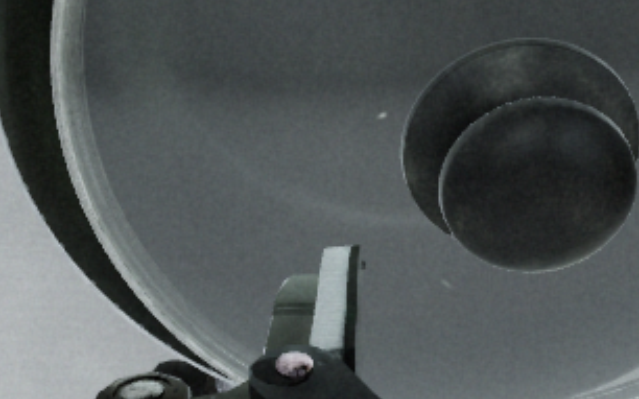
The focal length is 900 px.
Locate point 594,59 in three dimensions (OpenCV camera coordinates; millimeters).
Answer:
(65, -33, 211)

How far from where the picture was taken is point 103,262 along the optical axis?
31.3 cm

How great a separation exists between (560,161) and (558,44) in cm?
3.1

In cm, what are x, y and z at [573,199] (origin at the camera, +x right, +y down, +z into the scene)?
(5.6, 0.0, 20.0)

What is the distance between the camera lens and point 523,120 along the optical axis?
0.195 m

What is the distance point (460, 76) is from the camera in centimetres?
21.2

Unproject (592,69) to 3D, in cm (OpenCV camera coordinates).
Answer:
(6.4, -3.1, 21.1)

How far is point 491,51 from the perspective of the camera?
21.0 centimetres

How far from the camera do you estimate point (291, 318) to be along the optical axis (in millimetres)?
137

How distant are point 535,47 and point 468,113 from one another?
2.2 cm

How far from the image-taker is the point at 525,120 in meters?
0.195

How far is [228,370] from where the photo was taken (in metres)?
0.288

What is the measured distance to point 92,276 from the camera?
1.005 feet

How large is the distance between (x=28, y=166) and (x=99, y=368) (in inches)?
8.38

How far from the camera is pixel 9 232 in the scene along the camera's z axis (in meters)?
0.433
